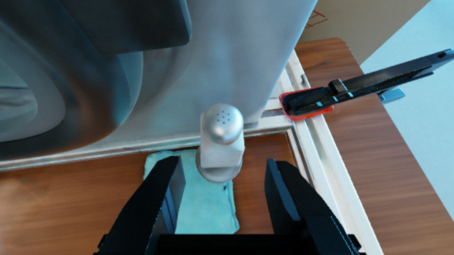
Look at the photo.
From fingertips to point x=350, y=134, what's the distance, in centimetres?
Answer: 21.7 centimeters
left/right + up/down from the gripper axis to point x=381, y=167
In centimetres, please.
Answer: Right by 20.2 centimeters / down by 8.3 centimeters
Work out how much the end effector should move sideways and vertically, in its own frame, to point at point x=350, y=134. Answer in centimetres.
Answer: Right by 17.7 centimeters / down by 5.7 centimeters
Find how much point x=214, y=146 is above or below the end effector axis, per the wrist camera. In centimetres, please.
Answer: Up by 1.0 centimeters
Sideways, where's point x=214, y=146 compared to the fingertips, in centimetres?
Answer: Left by 0.6 centimeters
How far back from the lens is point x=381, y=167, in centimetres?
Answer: 20.8 centimeters
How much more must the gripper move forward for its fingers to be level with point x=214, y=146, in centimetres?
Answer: 0.8 centimeters
